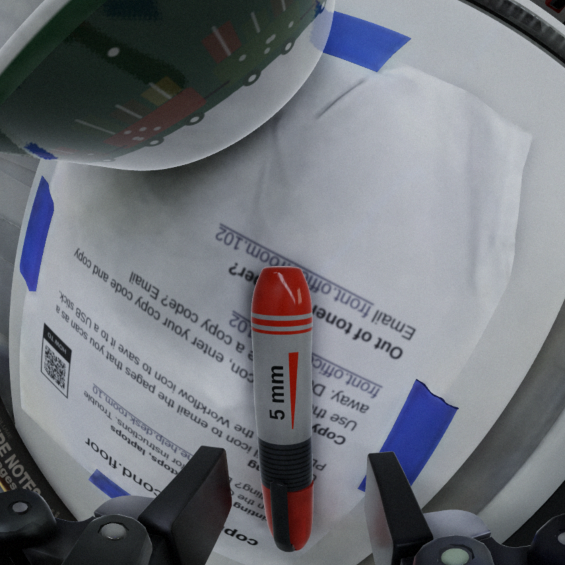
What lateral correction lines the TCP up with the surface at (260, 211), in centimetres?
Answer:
1.4 cm to the left.
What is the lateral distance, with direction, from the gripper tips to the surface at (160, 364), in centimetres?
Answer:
6.2 cm to the left.
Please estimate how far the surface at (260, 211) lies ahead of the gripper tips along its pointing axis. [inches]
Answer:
1.0 in.
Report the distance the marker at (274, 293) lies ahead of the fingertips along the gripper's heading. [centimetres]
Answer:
1.5 cm.
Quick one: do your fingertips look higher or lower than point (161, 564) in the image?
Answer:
Higher.
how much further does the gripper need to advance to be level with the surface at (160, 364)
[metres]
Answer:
0.040 m.
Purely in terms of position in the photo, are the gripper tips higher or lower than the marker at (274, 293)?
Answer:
Lower.
